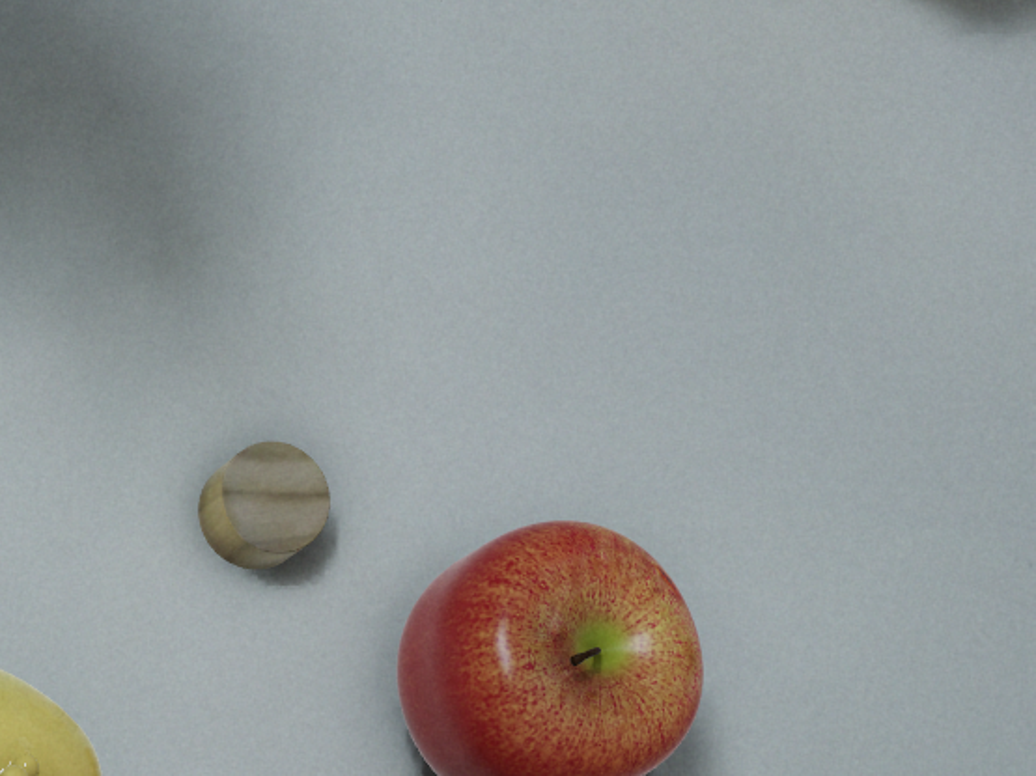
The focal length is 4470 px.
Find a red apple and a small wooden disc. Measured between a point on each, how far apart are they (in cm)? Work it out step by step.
Red apple: at (536, 666), depth ≈ 117.1 cm
Small wooden disc: at (260, 519), depth ≈ 121.2 cm
Offset in the image plane ≈ 8.2 cm
Depth offset = 121.2 - 117.1 = 4.1 cm
Total distance = √(offset in the image plane² + depth offset²) = √(8.2² + 4.1²) = 9.2 cm
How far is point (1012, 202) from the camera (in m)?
1.340
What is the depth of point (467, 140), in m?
1.286
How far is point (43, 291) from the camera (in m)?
1.232
